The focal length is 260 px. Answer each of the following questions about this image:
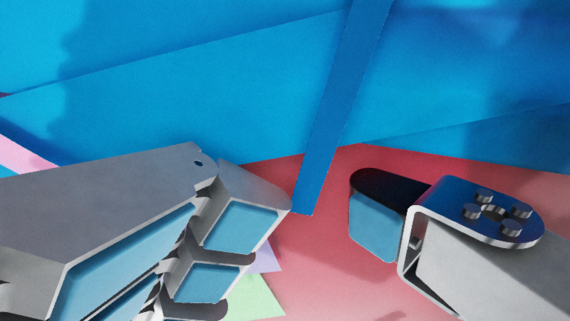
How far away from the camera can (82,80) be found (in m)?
0.085

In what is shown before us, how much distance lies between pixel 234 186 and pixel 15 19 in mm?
82

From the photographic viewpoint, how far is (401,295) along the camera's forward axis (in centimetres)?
15.6

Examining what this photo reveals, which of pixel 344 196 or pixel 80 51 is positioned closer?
pixel 80 51

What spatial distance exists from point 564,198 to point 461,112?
74 mm

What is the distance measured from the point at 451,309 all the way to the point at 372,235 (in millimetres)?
30

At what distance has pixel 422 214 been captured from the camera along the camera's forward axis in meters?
0.080

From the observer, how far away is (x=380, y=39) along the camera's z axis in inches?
2.99

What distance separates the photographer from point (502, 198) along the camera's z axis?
7.0cm

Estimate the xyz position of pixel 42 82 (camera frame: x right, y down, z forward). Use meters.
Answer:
(-0.082, -0.026, 0.089)

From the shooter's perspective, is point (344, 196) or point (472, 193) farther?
point (344, 196)

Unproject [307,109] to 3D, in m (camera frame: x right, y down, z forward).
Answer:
(0.008, -0.017, 0.088)

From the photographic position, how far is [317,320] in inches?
6.94

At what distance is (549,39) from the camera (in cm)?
7.4

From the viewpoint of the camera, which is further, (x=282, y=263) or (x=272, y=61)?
(x=282, y=263)

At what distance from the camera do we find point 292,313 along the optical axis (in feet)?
0.567

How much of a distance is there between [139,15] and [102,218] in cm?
6.0
